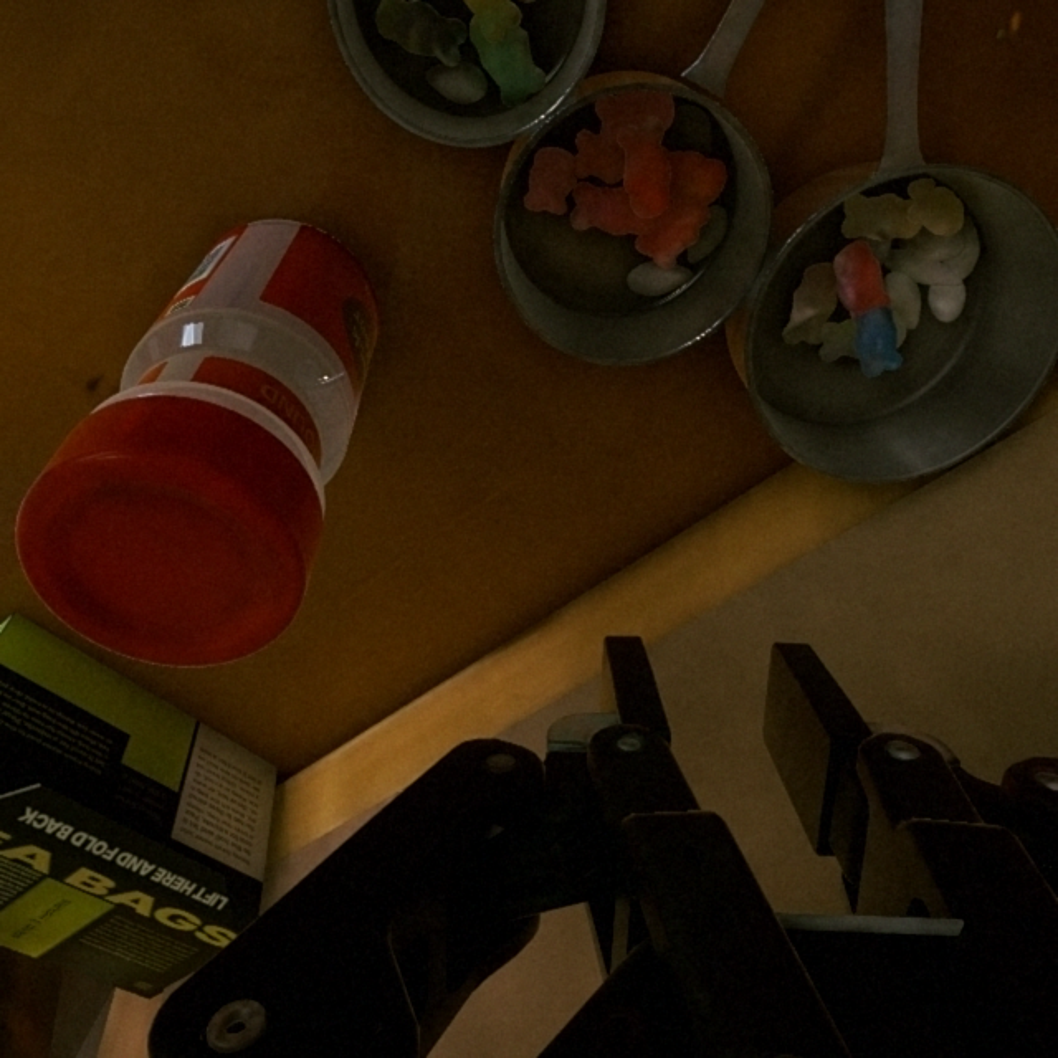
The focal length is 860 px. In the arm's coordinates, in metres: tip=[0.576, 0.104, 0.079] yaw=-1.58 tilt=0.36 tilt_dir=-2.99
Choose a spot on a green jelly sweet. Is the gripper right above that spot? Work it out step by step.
Green jelly sweet: pixel (410, 20)
Where the gripper would land: (620, 372)
Error right in the picture ≈ -0.060 m
Error up in the picture ≈ 0.099 m
Picture right, in the arm's axes = (cos(yaw), sin(yaw)) = (cos(-1.58), sin(-1.58)) = (-0.009, -1.000)
Picture up, in the arm's axes = (-sin(yaw), cos(yaw)) = (1.000, -0.009)
Move = error right · picture right + error up · picture up = -0.060 · (-0.009, -1.000) + 0.099 · (1.000, -0.009) = (0.100, 0.059) m
New position = tip + move = (0.576, 0.104) + (0.100, 0.059) = (0.676, 0.163) m
Length of the move = √(0.100² + 0.059²) = 0.116 m
Lined up (within 0.02 m)? 0.116 ≥ 0.02, so no
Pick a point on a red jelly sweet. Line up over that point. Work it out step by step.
Red jelly sweet: pixel (693, 212)
Where the gripper would land: (620, 372)
Error right in the picture ≈ 0.016 m
Error up in the picture ≈ 0.054 m
Picture right, in the arm's axes = (cos(yaw), sin(yaw)) = (cos(-1.58), sin(-1.58)) = (-0.009, -1.000)
Picture up, in the arm's axes = (-sin(yaw), cos(yaw)) = (1.000, -0.009)
Move = error right · picture right + error up · picture up = 0.016 · (-0.009, -1.000) + 0.054 · (1.000, -0.009) = (0.054, -0.016) m
New position = tip + move = (0.576, 0.104) + (0.054, -0.016) = (0.630, 0.088) m
Length of the move = √(0.054² + (-0.016)²) = 0.056 m
Lined up to begin with (within 0.02 m)? 0.056 ≥ 0.02, so no
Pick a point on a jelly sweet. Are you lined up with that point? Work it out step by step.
Jelly sweet: pixel (815, 290)
Where the gripper would land: (620, 372)
Error right in the picture ≈ 0.053 m
Error up in the picture ≈ 0.032 m
Picture right, in the arm's axes = (cos(yaw), sin(yaw)) = (cos(-1.58), sin(-1.58)) = (-0.009, -1.000)
Picture up, in the arm's axes = (-sin(yaw), cos(yaw)) = (1.000, -0.009)
Move = error right · picture right + error up · picture up = 0.053 · (-0.009, -1.000) + 0.032 · (1.000, -0.009) = (0.032, -0.053) m
New position = tip + move = (0.576, 0.104) + (0.032, -0.053) = (0.608, 0.051) m
Length of the move = √(0.032² + (-0.053)²) = 0.062 m
Lined up (within 0.02 m)? 0.062 ≥ 0.02, so no
